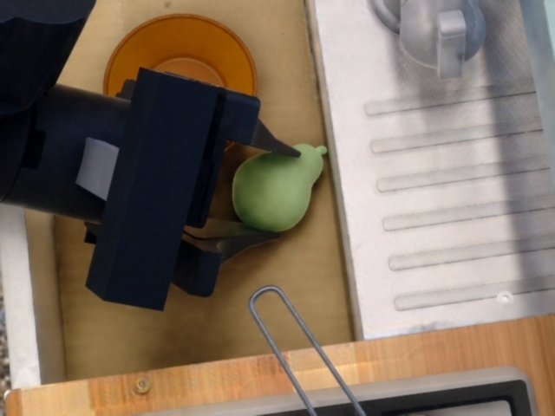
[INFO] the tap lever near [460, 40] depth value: 23 inches.
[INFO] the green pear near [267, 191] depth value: 28 inches.
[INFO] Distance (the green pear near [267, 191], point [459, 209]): 4 inches.
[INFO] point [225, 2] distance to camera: 31 inches.
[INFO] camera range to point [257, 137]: 27 inches.
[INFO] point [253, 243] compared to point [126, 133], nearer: Point [126, 133].
